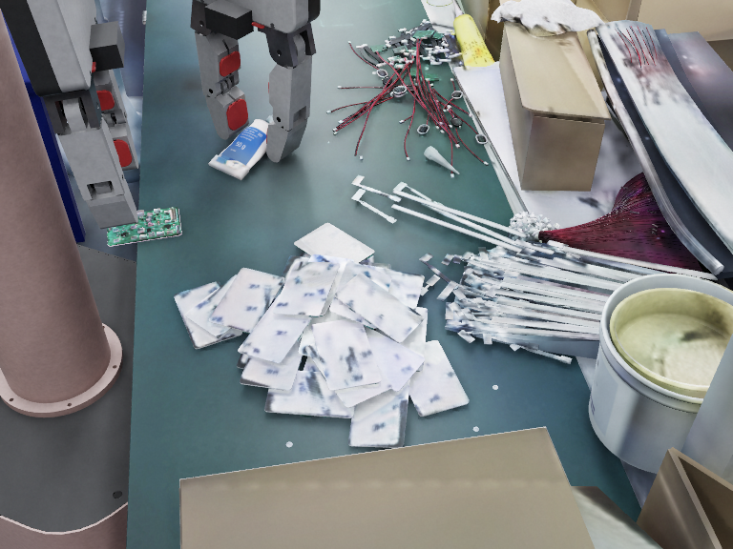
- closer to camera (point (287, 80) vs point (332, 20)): point (287, 80)
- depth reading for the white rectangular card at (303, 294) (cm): 77.7
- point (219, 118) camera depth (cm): 95.8
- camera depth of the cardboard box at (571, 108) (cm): 85.3
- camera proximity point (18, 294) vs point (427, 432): point (427, 432)
